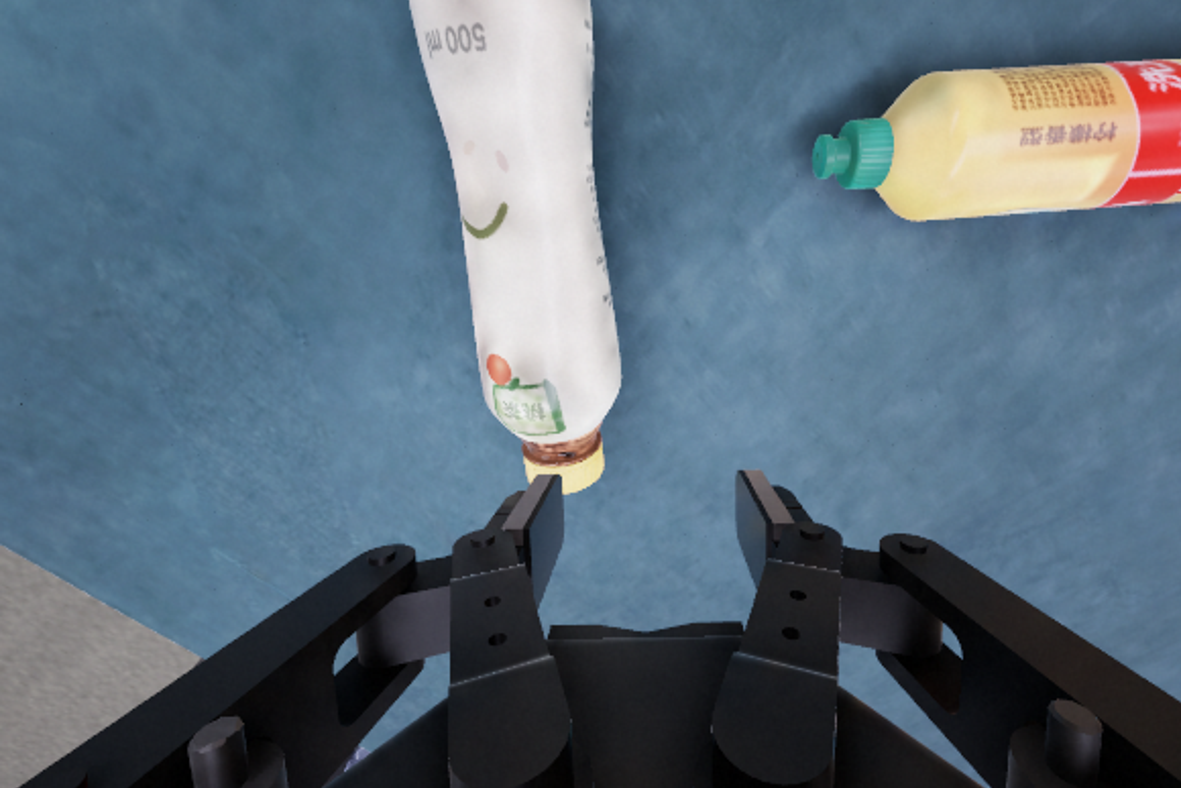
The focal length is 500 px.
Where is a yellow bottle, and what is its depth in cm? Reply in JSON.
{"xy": [1161, 141], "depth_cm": 19.1}
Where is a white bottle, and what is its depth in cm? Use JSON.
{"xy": [536, 304], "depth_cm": 19.9}
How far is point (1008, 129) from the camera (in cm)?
18.8
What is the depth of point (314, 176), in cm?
23.6
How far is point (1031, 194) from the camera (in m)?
0.20
